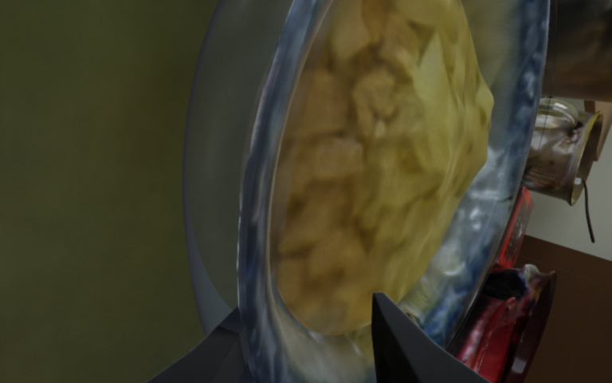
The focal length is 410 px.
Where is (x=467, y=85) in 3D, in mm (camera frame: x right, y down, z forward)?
(73, -48, 184)

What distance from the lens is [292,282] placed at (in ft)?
0.454

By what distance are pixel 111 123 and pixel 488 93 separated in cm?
17.0

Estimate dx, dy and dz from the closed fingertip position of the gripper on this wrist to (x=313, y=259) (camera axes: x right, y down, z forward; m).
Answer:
(0.000, -0.010, 0.027)

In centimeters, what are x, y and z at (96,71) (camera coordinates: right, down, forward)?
(-5.8, -3.3, 11.3)

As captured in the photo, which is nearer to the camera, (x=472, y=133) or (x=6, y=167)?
(x=6, y=167)

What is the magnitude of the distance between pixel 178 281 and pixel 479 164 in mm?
157

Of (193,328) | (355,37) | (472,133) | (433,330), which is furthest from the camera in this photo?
(433,330)

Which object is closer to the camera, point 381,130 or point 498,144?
point 381,130

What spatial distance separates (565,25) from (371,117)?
0.400m

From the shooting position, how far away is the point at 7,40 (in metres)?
0.096

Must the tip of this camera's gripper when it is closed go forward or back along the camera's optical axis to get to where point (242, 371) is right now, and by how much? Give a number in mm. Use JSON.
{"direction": "back", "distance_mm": 26}

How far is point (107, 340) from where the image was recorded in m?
0.138

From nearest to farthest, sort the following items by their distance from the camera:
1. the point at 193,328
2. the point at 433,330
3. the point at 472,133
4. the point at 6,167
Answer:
the point at 6,167 < the point at 193,328 < the point at 472,133 < the point at 433,330

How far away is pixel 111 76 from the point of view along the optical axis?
0.116 metres

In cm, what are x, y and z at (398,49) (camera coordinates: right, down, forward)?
(3.2, -4.9, 14.2)

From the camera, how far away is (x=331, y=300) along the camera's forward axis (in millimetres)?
155

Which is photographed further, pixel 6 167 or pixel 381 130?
pixel 381 130

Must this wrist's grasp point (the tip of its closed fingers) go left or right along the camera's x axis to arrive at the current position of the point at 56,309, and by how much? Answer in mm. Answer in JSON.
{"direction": "left", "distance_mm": 78}

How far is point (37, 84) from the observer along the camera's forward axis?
4.06 inches

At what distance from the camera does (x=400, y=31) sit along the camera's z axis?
0.145 meters

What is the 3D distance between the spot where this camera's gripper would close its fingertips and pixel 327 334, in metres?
0.060

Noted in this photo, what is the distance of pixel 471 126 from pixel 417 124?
0.055 m

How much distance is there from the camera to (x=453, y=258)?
23.0 cm

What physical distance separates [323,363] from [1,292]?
0.349 feet

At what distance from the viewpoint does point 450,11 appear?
0.526 ft
